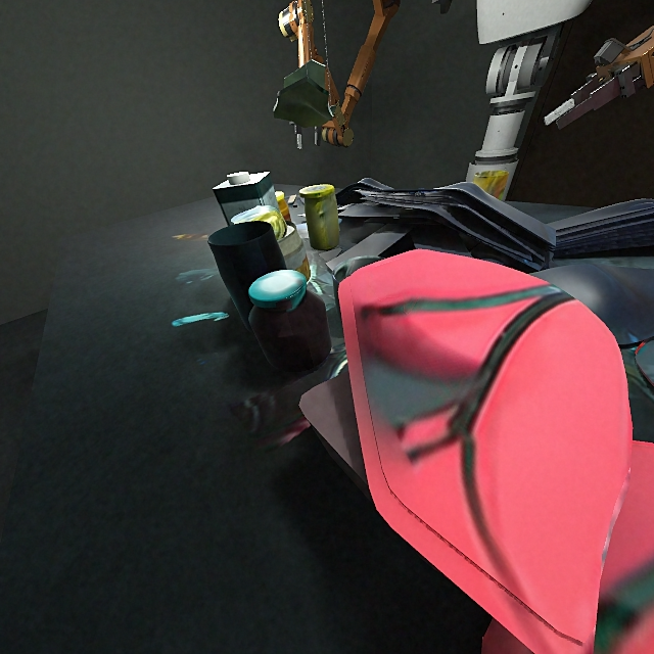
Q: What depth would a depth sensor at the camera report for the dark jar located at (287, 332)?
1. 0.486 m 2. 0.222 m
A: 2. 0.222 m
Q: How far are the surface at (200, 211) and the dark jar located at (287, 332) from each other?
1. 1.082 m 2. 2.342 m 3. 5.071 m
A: 1. 1.082 m
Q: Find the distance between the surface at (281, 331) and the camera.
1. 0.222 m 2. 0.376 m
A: 1. 0.222 m
